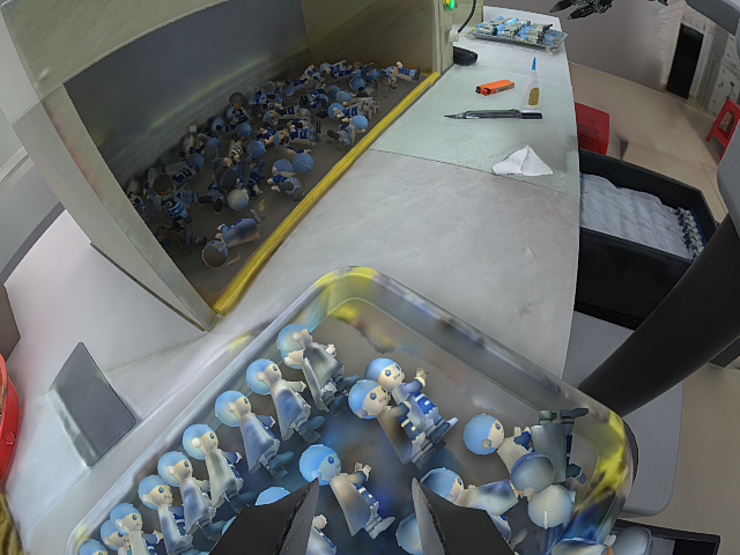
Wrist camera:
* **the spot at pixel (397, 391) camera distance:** 18.6 cm.
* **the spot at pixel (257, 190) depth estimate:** 33.2 cm.
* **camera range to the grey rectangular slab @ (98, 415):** 21.1 cm.
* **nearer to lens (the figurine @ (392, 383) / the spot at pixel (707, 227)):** The figurine @ (392, 383).
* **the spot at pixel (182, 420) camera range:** 18.8 cm.
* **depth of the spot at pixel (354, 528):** 13.8 cm.
